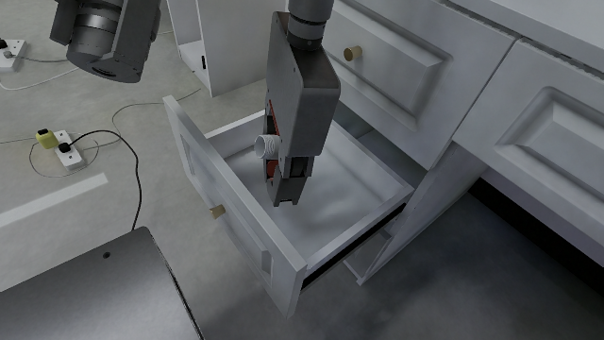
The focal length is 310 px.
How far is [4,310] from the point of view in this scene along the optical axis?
1.235ft

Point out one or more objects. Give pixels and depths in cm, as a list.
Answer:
- white power strip (61, 144): 101.5 cm

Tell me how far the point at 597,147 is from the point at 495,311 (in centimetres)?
75.4

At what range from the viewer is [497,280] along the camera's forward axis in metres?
0.928

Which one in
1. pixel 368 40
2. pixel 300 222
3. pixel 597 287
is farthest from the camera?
pixel 597 287

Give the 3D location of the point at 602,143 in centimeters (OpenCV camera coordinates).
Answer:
(28.9, -2.6, 29.6)

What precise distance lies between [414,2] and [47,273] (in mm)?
588

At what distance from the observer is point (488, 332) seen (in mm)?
828

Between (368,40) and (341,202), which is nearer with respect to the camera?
(368,40)

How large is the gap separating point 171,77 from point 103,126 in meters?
0.373

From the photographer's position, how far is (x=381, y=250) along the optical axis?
27.39 inches

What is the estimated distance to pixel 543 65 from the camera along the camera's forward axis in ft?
0.995

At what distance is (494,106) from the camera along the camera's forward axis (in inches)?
14.02

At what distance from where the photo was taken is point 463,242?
999 mm

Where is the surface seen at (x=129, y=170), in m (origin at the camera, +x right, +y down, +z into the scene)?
(-0.583, 0.002, 1.041)

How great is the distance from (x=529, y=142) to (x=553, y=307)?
0.842 m

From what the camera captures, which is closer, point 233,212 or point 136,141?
point 233,212

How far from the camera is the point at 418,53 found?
0.409 meters
